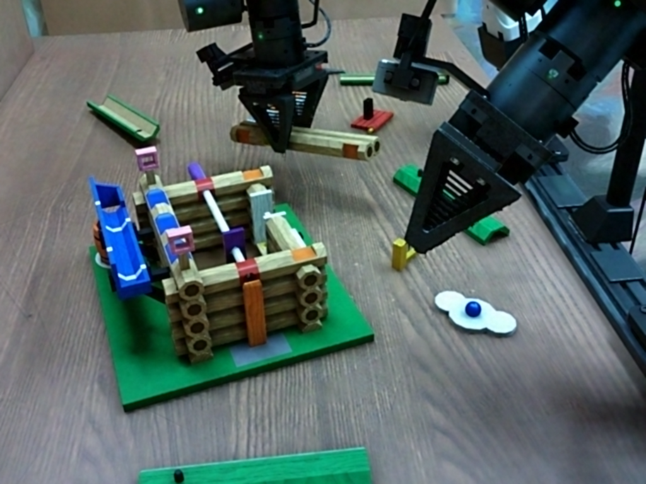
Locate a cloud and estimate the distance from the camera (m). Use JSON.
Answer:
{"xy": [453, 309], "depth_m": 0.699}

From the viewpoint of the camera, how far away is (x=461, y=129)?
48.1 cm

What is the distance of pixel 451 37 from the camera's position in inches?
53.43

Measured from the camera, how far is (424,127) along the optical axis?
104.4 centimetres

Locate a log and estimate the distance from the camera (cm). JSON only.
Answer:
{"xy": [212, 276], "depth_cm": 61.5}

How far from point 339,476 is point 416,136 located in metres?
0.598

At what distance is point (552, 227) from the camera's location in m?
0.808

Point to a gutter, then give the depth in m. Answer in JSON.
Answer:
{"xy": [134, 276], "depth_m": 0.630}

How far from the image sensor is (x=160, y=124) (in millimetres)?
1074

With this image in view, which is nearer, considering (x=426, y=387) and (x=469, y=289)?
(x=426, y=387)

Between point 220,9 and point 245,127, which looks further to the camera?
point 245,127

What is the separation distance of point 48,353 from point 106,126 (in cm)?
48.8

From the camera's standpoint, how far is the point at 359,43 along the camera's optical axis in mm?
1340

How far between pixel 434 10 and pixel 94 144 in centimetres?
77.8

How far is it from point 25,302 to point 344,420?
35.8cm

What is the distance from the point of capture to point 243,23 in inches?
56.74

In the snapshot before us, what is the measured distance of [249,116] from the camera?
3.577 feet

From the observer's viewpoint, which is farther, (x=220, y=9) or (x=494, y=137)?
(x=220, y=9)

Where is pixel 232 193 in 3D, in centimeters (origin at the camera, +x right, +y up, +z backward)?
(-9.5, 5.1, -76.1)

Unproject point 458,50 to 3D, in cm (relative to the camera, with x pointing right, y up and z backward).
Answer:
(24.4, 34.5, -130.1)
